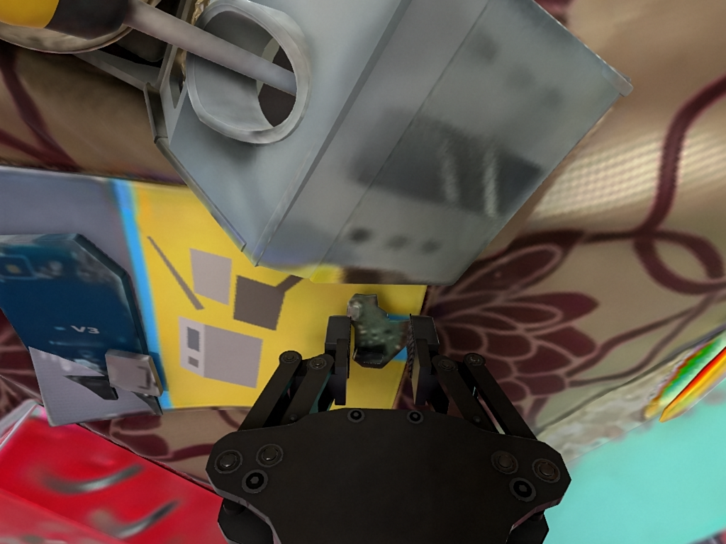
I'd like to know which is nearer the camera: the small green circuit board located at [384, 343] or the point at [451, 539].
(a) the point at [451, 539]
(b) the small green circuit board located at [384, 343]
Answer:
a
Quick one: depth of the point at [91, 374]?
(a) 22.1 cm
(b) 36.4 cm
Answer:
a
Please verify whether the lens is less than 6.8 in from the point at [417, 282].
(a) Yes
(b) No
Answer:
a
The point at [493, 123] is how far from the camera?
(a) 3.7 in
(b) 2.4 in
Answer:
a
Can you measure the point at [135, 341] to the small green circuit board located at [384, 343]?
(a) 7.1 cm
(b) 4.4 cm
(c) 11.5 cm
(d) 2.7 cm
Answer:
c
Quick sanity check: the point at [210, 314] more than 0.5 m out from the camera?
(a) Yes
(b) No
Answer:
b
